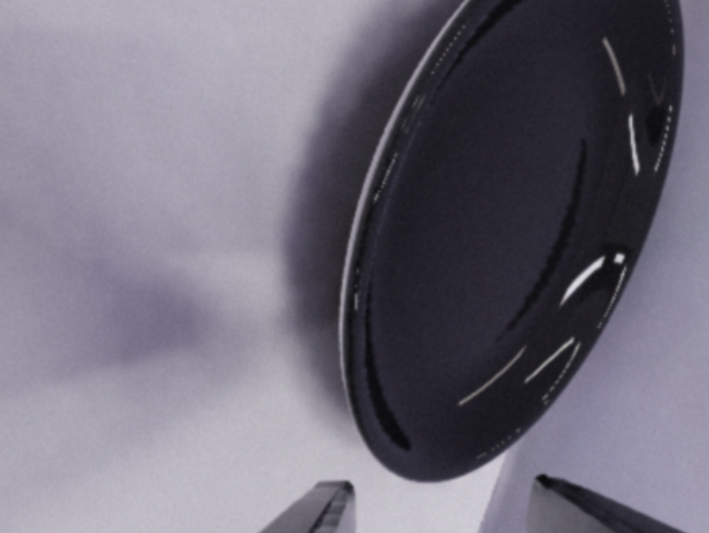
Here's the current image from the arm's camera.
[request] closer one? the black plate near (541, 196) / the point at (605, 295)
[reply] the black plate near (541, 196)
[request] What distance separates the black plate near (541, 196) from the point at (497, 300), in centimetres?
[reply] 3.5cm
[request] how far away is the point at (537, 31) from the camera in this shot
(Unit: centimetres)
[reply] 15.9cm
